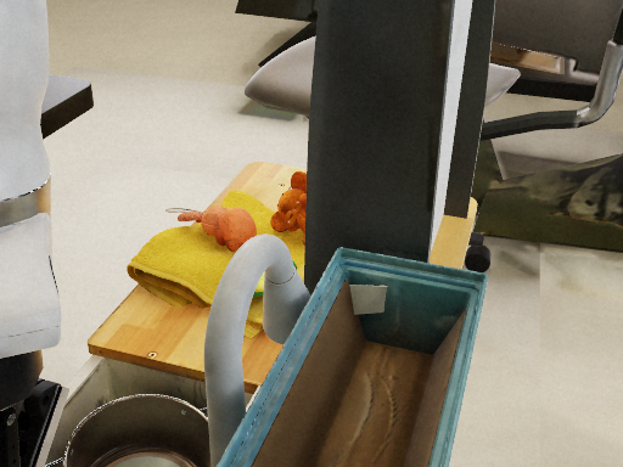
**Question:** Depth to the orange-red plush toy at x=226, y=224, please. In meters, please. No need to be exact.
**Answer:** 0.7 m

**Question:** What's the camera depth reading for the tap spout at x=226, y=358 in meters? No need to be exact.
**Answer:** 0.4 m

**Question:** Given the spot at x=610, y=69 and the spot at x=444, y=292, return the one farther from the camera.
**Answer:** The spot at x=610, y=69

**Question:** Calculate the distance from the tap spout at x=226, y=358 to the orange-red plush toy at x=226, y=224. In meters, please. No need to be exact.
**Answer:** 0.4 m

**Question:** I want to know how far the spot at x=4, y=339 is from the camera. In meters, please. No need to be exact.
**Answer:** 0.3 m

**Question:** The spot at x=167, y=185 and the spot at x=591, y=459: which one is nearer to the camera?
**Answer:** The spot at x=591, y=459

